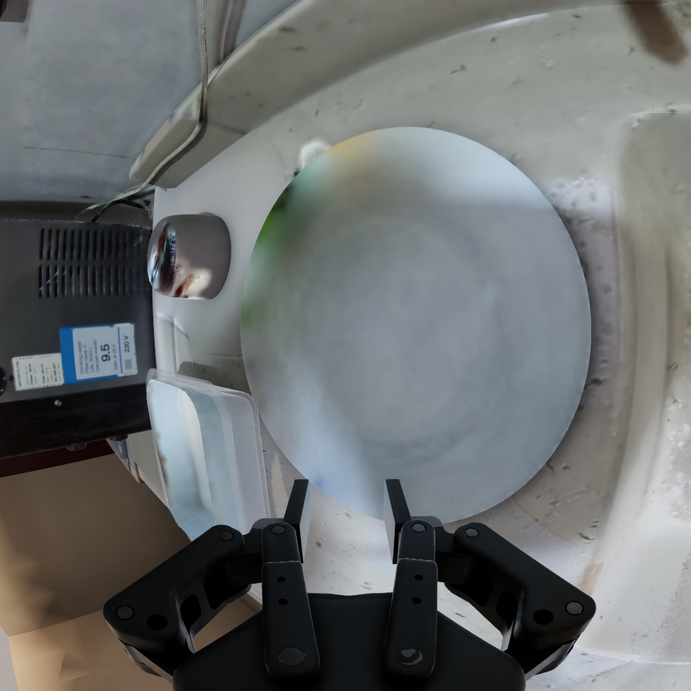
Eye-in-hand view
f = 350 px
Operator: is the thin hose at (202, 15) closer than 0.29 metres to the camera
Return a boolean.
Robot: True
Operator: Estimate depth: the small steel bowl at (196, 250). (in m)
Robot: 0.293 metres.
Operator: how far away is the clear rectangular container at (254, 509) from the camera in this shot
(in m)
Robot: 0.294 metres.
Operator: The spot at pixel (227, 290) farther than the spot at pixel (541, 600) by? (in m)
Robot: 0.264 metres.
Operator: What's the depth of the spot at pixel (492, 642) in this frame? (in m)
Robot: 0.177 metres.
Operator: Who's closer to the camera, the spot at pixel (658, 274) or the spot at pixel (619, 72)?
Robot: The spot at pixel (619, 72).
